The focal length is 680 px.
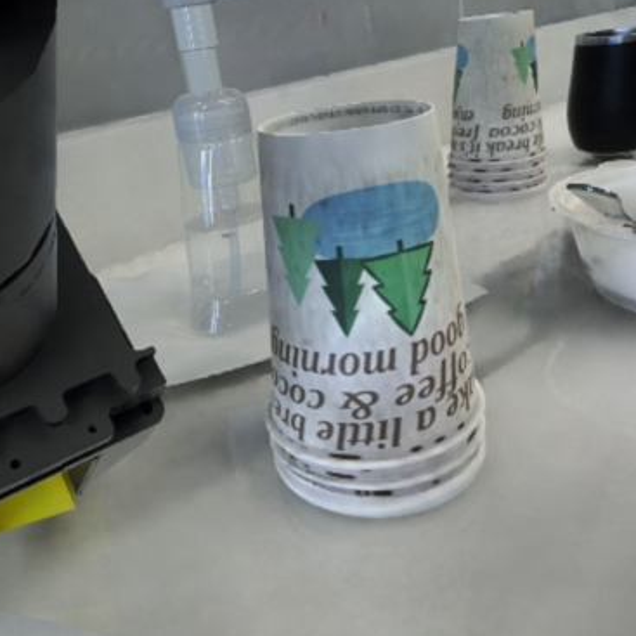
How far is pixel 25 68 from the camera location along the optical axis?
86 mm

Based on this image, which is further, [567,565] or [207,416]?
[207,416]

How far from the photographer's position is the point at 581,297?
1.304 ft

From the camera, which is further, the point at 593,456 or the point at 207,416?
the point at 207,416

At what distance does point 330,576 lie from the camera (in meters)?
0.22

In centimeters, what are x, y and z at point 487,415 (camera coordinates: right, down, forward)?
(7.6, 4.4, 29.9)

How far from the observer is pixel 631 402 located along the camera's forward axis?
0.961 feet

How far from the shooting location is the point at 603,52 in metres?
0.62

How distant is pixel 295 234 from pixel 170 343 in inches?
7.44

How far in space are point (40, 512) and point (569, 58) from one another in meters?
1.01

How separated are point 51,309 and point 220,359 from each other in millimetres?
194

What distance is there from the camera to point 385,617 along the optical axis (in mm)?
205

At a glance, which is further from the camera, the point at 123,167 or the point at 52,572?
the point at 123,167

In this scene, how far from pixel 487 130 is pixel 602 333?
280 mm

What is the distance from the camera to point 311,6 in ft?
2.20

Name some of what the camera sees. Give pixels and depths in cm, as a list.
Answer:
- black tumbler (617, 104): 63.1 cm

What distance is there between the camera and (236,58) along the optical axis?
624 millimetres

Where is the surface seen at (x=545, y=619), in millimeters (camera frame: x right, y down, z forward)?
(68, 91, 197)
